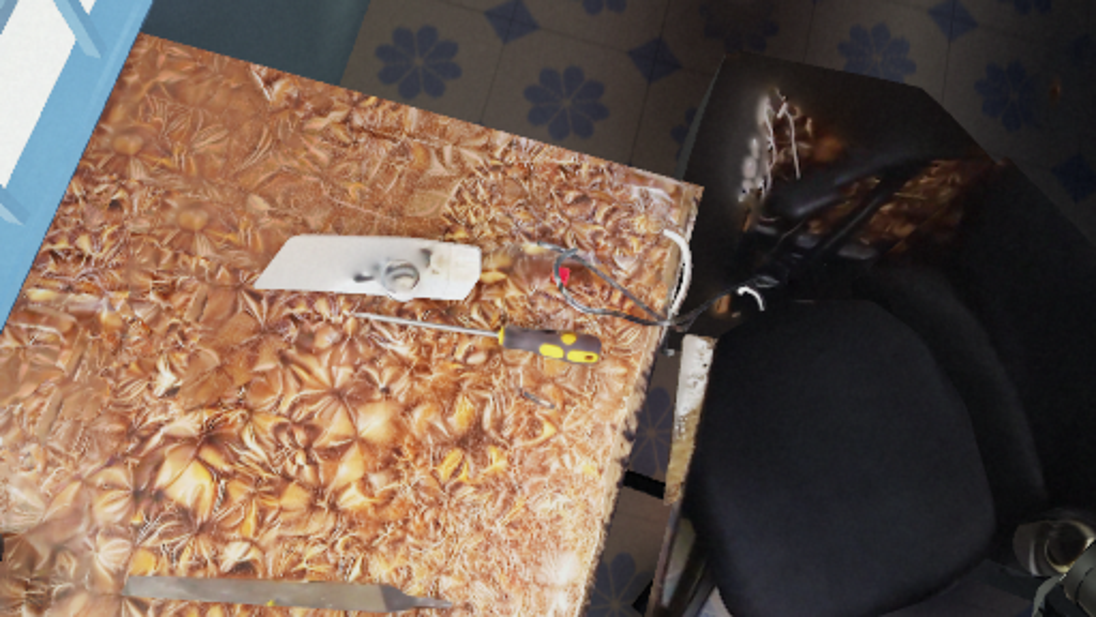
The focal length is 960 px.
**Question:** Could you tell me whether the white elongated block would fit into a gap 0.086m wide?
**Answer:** yes

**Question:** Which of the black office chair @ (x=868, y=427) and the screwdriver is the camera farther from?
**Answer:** the black office chair

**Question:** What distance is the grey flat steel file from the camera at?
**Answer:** approx. 0.89m

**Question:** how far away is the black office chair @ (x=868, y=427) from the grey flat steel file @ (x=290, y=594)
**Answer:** approx. 0.85m

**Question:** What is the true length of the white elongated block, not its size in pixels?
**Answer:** approx. 0.21m

